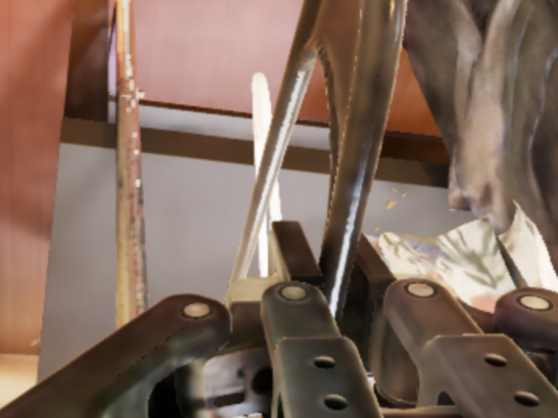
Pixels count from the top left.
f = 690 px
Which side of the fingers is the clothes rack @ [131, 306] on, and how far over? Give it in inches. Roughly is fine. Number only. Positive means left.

3

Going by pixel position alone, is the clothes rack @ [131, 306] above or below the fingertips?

below

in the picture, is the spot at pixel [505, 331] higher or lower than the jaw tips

lower

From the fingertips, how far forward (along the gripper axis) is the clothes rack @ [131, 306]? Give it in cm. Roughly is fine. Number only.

31

